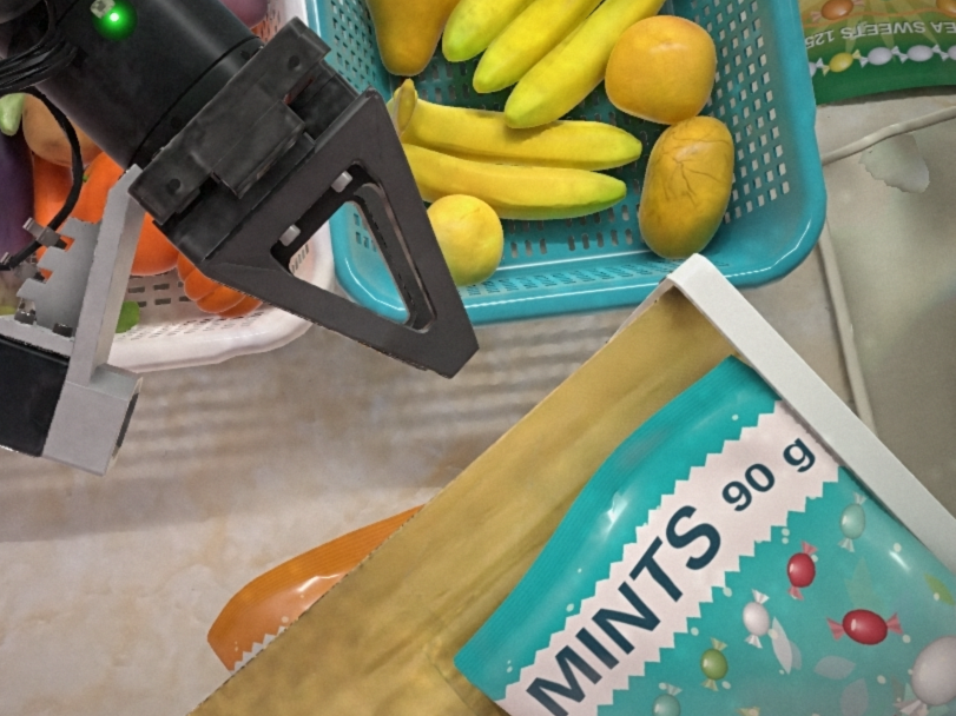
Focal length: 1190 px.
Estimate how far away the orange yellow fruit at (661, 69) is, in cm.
67.2
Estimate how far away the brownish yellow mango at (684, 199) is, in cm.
69.8
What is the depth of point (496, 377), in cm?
73.6
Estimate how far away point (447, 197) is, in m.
0.70
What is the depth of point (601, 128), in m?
0.72
